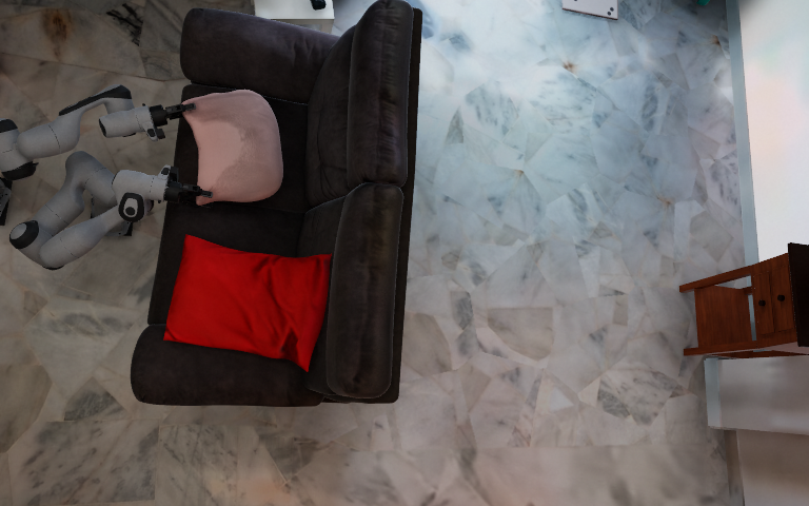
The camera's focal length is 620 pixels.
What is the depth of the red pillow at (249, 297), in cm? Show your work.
Physical span ≈ 55.5 cm
Endpoints: (176, 281), (324, 314)
Span in the image = √((324 - 176)² + (314 - 281)²) = 152 px
Distance = focal length · physical span / span in the image = 620 · 55.5 / 152 = 226.4 cm
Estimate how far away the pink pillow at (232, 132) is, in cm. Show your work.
Physical span ≈ 41.8 cm
Endpoints: (226, 92), (243, 202)
Span in the image = √((243 - 226)² + (202 - 92)²) = 111 px
Distance = focal length · physical span / span in the image = 620 · 41.8 / 111 = 233.5 cm
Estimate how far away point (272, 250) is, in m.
2.41
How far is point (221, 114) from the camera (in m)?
2.28
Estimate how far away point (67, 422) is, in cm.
253.8
